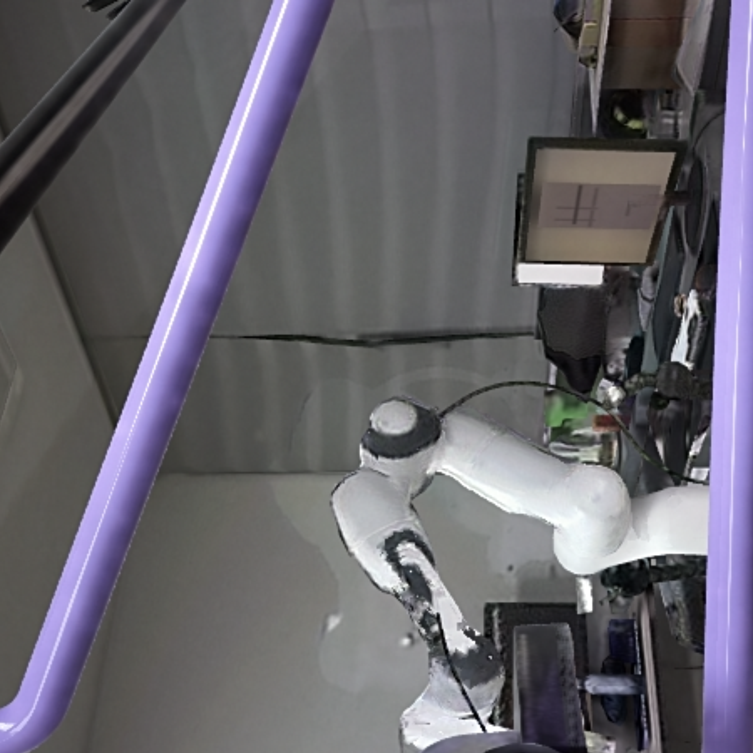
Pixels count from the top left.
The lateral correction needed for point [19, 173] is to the left.
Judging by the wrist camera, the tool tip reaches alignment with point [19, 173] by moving up.
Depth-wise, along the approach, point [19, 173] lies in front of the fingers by 24.5 cm.
